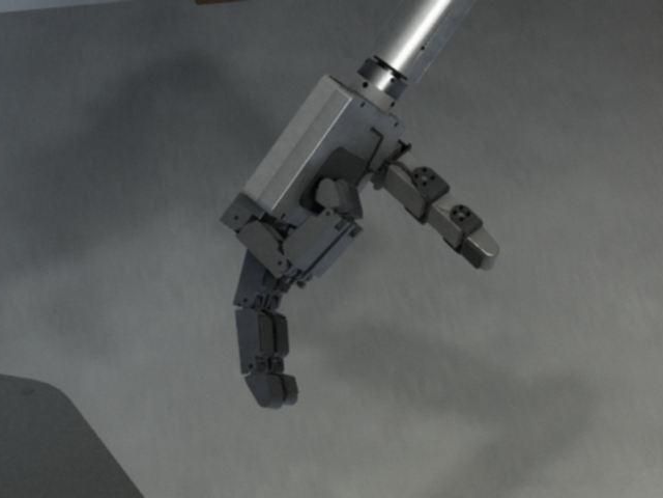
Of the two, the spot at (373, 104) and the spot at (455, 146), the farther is the spot at (455, 146).
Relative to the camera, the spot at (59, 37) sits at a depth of 12.6 ft.
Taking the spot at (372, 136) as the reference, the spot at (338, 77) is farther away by 5.8 ft.
